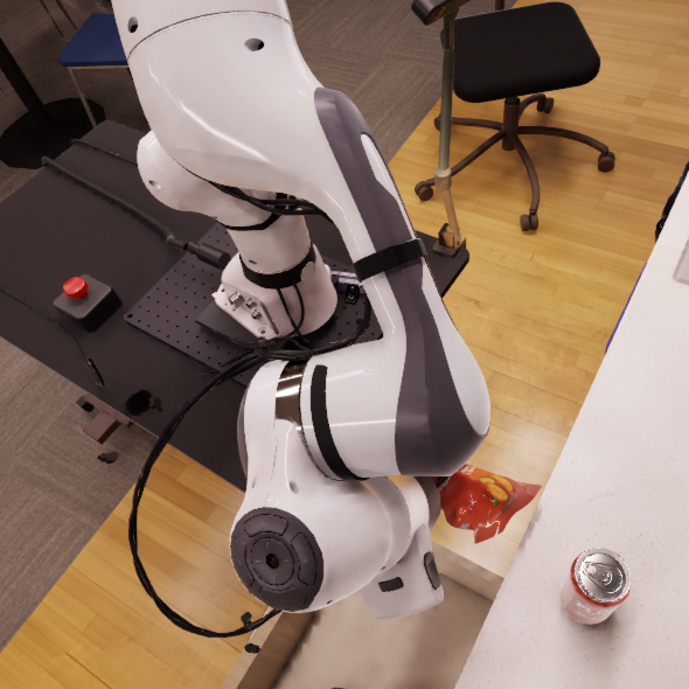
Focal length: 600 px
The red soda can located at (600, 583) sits 0.567 metres from the camera.
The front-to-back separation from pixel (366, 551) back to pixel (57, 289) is 0.855 metres.
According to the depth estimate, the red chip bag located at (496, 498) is 0.643 metres from the camera.
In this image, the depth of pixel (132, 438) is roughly 1.918 metres.
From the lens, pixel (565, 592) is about 0.615 metres away.
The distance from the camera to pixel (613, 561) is 0.578 metres.
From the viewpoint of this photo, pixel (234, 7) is 0.366 metres away.
